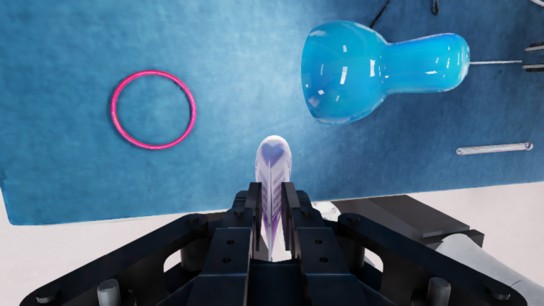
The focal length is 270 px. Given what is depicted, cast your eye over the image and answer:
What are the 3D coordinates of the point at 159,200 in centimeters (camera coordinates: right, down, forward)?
(-18.4, 7.7, 44.4)

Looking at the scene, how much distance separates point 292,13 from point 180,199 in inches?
13.91

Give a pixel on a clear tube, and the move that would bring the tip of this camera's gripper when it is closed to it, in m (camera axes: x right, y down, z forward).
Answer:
[478, 149], offset (0.448, -0.037, 0.438)

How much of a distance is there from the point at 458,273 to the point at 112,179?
0.452 metres

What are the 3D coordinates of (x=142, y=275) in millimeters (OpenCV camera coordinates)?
(-41, 38, 85)

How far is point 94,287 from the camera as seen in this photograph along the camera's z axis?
7.3cm

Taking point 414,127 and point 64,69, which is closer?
point 64,69

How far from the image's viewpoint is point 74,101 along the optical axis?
0.382 meters

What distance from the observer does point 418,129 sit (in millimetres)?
555

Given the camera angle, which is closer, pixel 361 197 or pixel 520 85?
pixel 361 197

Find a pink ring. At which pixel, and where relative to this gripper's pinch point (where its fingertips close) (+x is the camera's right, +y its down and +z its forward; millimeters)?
[193, 116], offset (-123, -85, 270)

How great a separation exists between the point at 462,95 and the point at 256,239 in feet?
2.030

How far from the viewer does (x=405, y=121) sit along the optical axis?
1.777ft

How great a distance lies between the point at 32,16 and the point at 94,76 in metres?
0.095

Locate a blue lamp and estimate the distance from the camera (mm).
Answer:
(437,63), 216 mm

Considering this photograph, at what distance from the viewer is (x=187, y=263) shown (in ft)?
0.351

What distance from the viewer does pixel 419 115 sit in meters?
0.547

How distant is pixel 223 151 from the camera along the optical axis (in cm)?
45.5

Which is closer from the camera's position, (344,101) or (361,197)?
(344,101)

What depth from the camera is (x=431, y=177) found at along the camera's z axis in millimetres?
592
